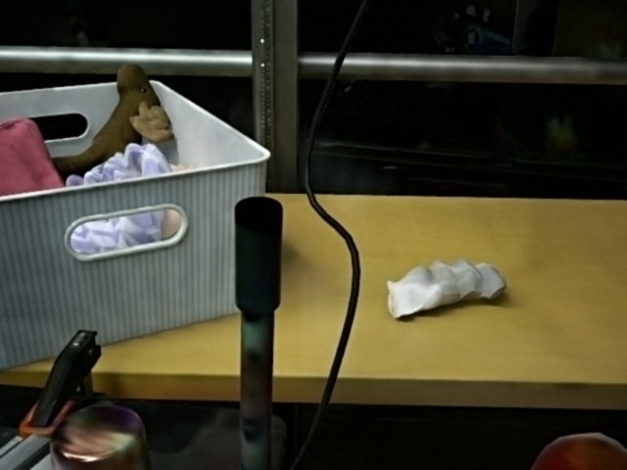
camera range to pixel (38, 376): 0.673m.
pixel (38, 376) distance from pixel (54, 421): 0.139m.
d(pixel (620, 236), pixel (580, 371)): 0.340m.
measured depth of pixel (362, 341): 0.723m.
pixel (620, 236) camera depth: 0.962m.
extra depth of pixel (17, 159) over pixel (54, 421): 0.304m.
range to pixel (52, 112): 0.966m.
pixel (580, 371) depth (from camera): 0.681m.
